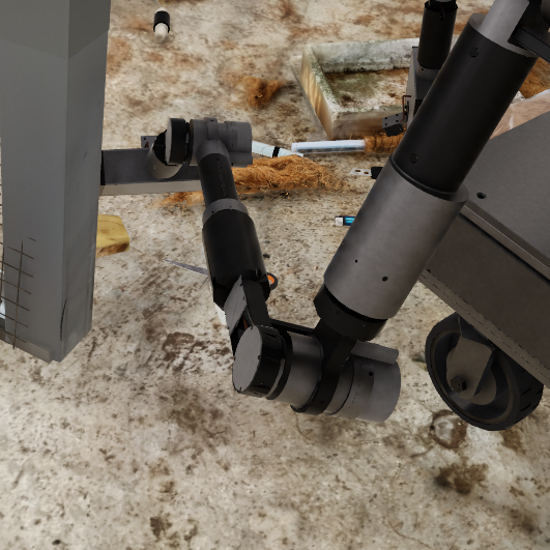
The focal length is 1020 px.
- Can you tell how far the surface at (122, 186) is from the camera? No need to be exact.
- ~125 centimetres.
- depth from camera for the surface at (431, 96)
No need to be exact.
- ~74 centimetres.
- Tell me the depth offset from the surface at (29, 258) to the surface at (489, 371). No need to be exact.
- ~17 centimetres.
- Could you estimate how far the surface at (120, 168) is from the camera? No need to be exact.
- ~123 centimetres.
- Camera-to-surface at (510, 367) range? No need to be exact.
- ~120 centimetres.
